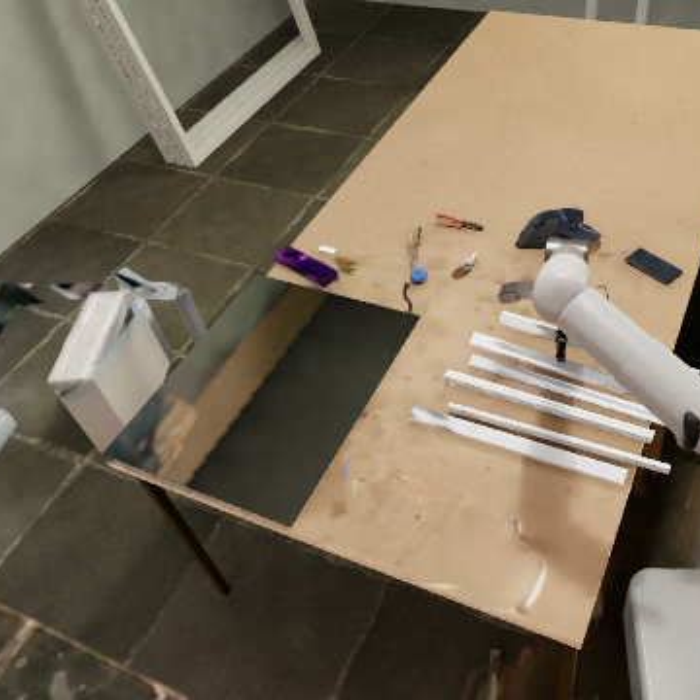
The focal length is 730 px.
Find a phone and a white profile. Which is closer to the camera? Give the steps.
Phone: pixel (658, 271), depth ≈ 193.2 cm
White profile: pixel (566, 391), depth ≈ 168.5 cm
Comparison: 168.5 < 193.2
Answer: white profile
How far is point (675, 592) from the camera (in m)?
1.854
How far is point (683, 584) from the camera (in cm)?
186.5
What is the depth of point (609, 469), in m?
1.529
